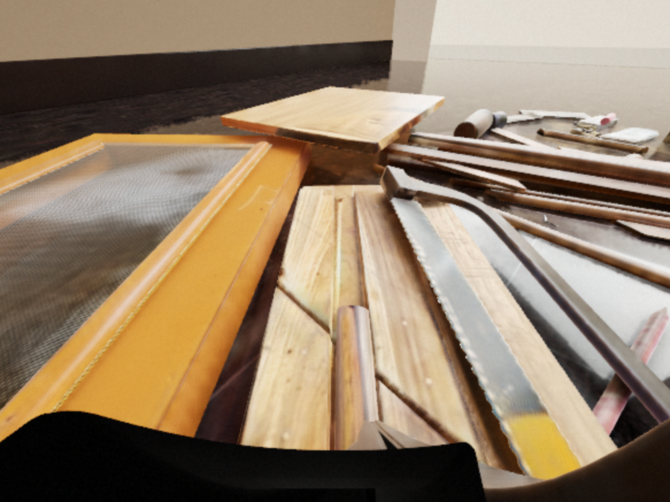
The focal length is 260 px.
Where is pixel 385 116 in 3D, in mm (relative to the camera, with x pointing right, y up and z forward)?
(82, 210, 411)

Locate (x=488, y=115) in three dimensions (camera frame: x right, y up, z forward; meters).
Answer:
(0.296, 0.256, 0.490)

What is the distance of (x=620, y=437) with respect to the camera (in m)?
0.13

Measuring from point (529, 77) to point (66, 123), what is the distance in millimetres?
1623

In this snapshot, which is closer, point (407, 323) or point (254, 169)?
point (407, 323)

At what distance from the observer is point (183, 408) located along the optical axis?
126 millimetres

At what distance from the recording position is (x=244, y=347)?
17.5 cm

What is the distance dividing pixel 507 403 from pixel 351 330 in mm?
73

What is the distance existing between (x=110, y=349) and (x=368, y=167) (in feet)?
1.20

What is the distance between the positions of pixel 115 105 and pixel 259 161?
0.79 meters

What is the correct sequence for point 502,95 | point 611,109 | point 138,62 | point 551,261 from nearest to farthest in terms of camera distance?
point 551,261 → point 611,109 → point 502,95 → point 138,62

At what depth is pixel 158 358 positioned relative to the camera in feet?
0.44

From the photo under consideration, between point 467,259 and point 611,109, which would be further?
point 611,109

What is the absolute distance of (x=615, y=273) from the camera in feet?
0.71

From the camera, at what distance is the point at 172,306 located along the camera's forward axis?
0.16 meters

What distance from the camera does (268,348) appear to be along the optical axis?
12.6 centimetres

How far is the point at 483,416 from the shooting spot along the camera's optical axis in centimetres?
10.7
